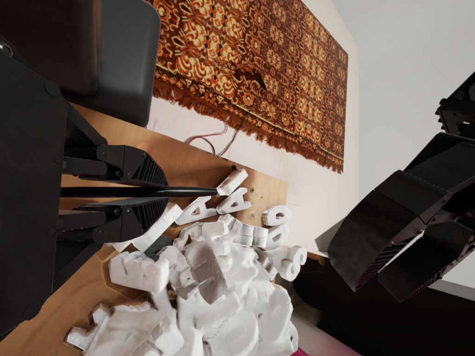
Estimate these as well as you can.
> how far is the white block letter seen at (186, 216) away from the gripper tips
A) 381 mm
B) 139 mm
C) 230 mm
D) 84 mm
D) 84 mm
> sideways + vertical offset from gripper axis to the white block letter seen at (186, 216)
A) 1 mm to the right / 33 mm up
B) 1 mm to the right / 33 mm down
B) 1 mm to the right / 33 mm down
